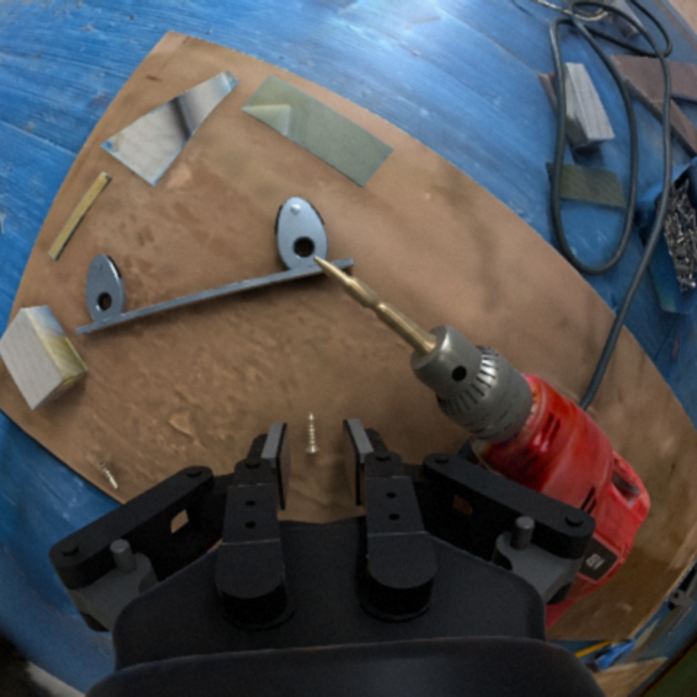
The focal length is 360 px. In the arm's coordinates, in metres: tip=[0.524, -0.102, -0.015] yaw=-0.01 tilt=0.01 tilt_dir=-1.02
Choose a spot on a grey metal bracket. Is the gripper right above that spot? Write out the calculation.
Grey metal bracket: pixel (299, 221)
Spot straight below the gripper: (315, 433)
Gap right in the image ≈ -0.002 m
Gap up in the image ≈ 0.096 m
Image right, in the arm's axes = (cos(yaw), sin(yaw)) = (cos(-0.01), sin(-0.01)) = (1.000, -0.010)
Image up, in the arm's axes = (-sin(yaw), cos(yaw)) = (0.010, 1.000)
Move = gap right · image right + gap up · image up = -0.002 · (1.000, -0.010) + 0.096 · (0.010, 1.000) = (-0.001, 0.096) m
Goal = tip + move = (0.524, -0.102) + (-0.001, 0.096) = (0.523, -0.006) m
Length of the move = √((-0.001)² + 0.096²) = 0.096 m
Lined up (within 0.02 m)? 0.096 ≥ 0.02, so no
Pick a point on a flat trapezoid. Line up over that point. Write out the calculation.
Flat trapezoid: pixel (150, 131)
Spot straight below the gripper: (315, 433)
Gap right in the image ≈ -0.072 m
Gap up in the image ≈ 0.151 m
Image right, in the arm's axes = (cos(yaw), sin(yaw)) = (cos(-0.01), sin(-0.01)) = (1.000, -0.010)
Image up, in the arm's axes = (-sin(yaw), cos(yaw)) = (0.010, 1.000)
Move = gap right · image right + gap up · image up = -0.072 · (1.000, -0.010) + 0.151 · (0.010, 1.000) = (-0.070, 0.152) m
Goal = tip + move = (0.524, -0.102) + (-0.070, 0.152) = (0.454, 0.050) m
Length of the move = √((-0.070)² + 0.152²) = 0.167 m
Lined up to begin with (within 0.02 m)? 0.167 ≥ 0.02, so no
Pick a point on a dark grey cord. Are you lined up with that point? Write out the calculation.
Dark grey cord: pixel (562, 237)
Spot straight below the gripper: (315, 433)
Gap right in the image ≈ 0.152 m
Gap up in the image ≈ 0.097 m
Image right, in the arm's axes = (cos(yaw), sin(yaw)) = (cos(-0.01), sin(-0.01)) = (1.000, -0.010)
Image up, in the arm's axes = (-sin(yaw), cos(yaw)) = (0.010, 1.000)
Move = gap right · image right + gap up · image up = 0.152 · (1.000, -0.010) + 0.097 · (0.010, 1.000) = (0.153, 0.095) m
Goal = tip + move = (0.524, -0.102) + (0.153, 0.095) = (0.677, -0.007) m
Length of the move = √(0.153² + 0.095²) = 0.180 m
Lined up (within 0.02 m)? 0.180 ≥ 0.02, so no
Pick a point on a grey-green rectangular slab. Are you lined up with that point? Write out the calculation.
Grey-green rectangular slab: pixel (357, 150)
Spot straight below the gripper: (315, 433)
Gap right in the image ≈ 0.026 m
Gap up in the image ≈ 0.130 m
Image right, in the arm's axes = (cos(yaw), sin(yaw)) = (cos(-0.01), sin(-0.01)) = (1.000, -0.010)
Image up, in the arm's axes = (-sin(yaw), cos(yaw)) = (0.010, 1.000)
Move = gap right · image right + gap up · image up = 0.026 · (1.000, -0.010) + 0.130 · (0.010, 1.000) = (0.027, 0.130) m
Goal = tip + move = (0.524, -0.102) + (0.027, 0.130) = (0.551, 0.028) m
Length of the move = √(0.027² + 0.130²) = 0.133 m
Lined up (within 0.02 m)? 0.133 ≥ 0.02, so no
